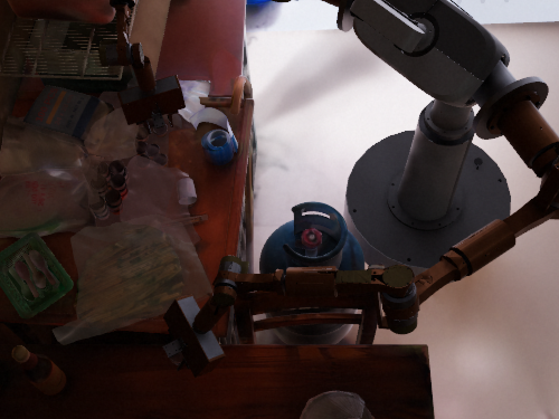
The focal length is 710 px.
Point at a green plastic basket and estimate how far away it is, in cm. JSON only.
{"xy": [34, 239], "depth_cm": 179.7}
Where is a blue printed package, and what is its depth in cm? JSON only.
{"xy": [62, 117], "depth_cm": 195.0}
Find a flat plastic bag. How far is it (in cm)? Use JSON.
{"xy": [135, 208], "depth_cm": 182.6}
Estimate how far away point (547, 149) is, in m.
1.393
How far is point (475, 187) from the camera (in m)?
2.373
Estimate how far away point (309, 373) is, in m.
1.726
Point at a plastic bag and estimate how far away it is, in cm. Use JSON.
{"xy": [332, 409], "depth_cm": 148.7}
